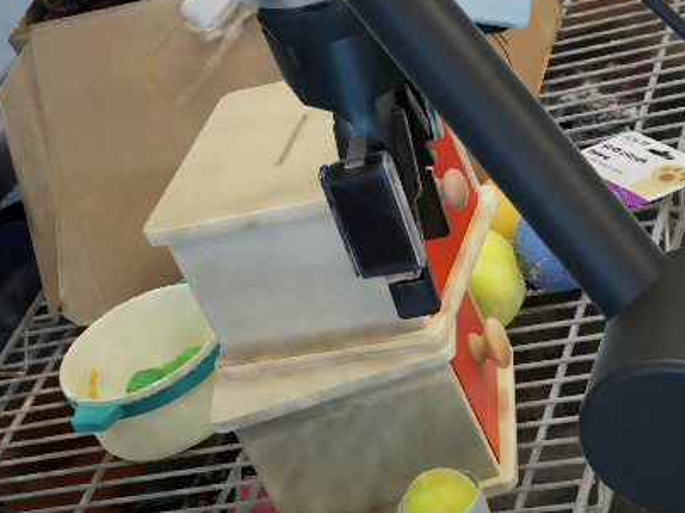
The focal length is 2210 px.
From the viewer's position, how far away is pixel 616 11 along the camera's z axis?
2.187 metres

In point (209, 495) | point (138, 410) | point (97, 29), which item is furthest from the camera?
point (209, 495)

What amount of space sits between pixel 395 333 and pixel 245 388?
0.100 m

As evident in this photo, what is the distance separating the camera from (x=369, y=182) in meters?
1.004

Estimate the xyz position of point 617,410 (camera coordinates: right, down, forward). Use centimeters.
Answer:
(7.5, 4.2, 59.6)

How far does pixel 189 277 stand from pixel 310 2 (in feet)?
1.055

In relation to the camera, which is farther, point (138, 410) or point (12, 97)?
point (12, 97)

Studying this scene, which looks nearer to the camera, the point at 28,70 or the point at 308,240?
the point at 308,240

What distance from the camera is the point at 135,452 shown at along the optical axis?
1474 mm

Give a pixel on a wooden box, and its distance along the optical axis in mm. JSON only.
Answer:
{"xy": [332, 442], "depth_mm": 1290}

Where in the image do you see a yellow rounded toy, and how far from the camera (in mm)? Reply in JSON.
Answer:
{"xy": [432, 507], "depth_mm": 1184}

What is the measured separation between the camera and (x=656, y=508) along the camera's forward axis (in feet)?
2.014

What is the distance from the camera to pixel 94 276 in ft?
5.387

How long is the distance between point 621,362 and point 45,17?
1145 millimetres

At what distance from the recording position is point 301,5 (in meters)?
0.989

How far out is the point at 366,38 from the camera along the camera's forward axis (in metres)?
1.008

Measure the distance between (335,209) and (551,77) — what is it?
123.0cm

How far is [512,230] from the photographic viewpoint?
146.9cm

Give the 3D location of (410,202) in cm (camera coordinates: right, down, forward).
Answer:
(3.2, -2.5, 104.8)
